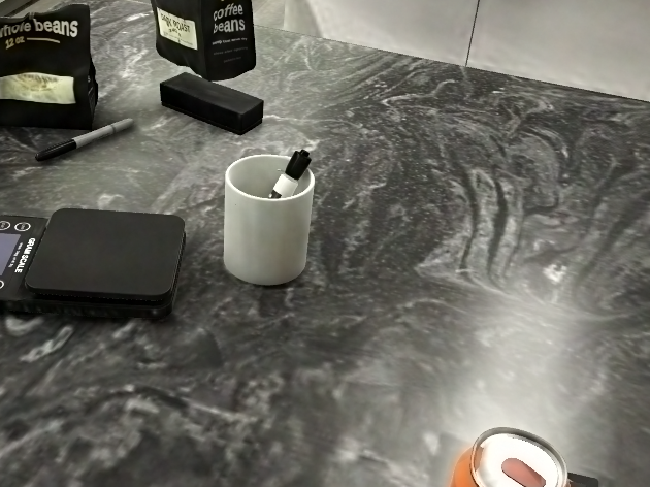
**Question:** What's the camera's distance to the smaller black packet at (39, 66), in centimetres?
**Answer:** 102.0

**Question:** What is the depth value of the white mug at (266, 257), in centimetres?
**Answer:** 83.3

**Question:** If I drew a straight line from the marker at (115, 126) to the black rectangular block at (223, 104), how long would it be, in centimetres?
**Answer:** 12.9

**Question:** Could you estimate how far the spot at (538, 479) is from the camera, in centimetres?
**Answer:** 48.7

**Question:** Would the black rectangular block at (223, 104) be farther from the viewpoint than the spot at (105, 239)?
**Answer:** yes

